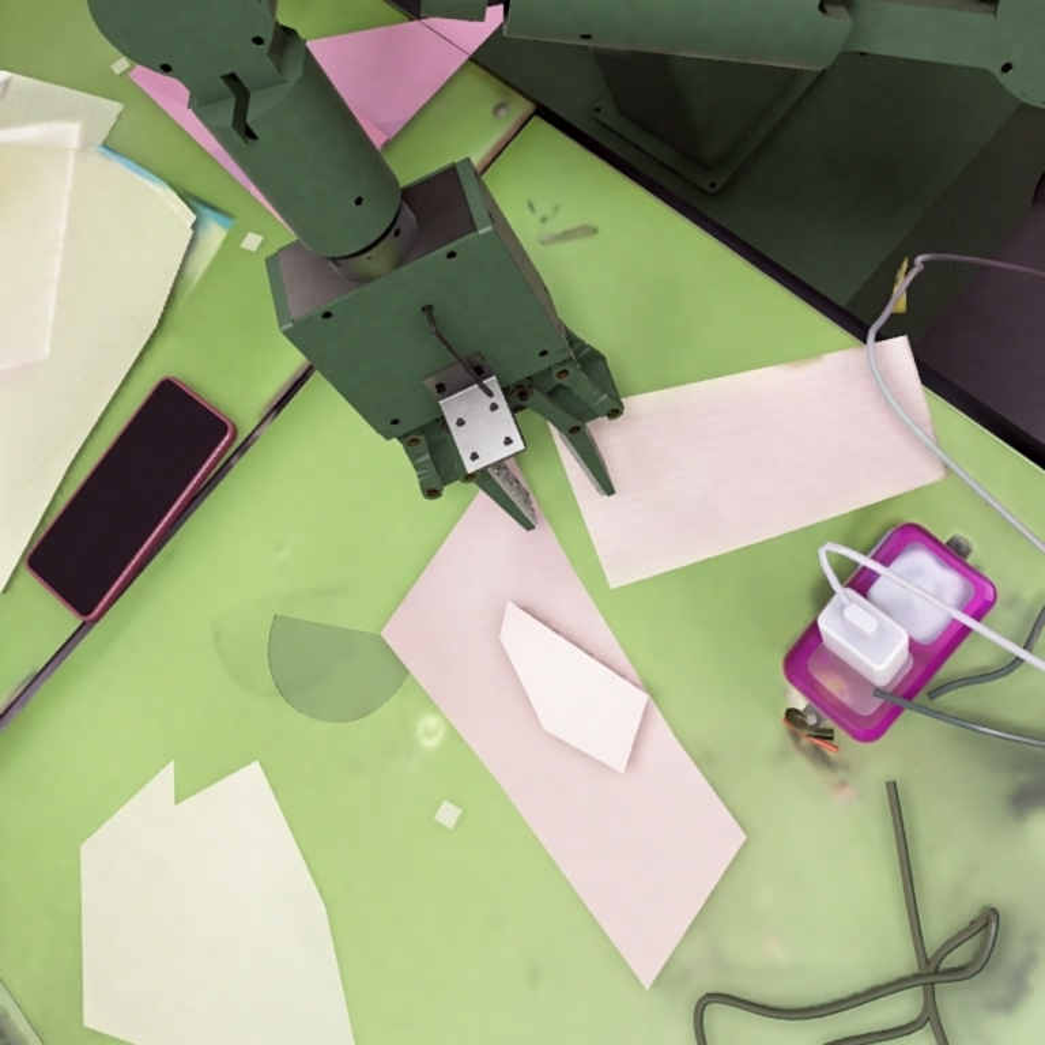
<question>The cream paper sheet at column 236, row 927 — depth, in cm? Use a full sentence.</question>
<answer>The range from the camera to the cream paper sheet at column 236, row 927 is 72.6 centimeters.</answer>
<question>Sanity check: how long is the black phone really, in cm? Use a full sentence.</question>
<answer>At its longest, the black phone measures roughly 15.6 centimeters.</answer>
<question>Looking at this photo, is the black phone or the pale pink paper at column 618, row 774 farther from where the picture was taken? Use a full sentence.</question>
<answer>Of the black phone and the pale pink paper at column 618, row 774, the more distant from the viewpoint is the black phone.</answer>
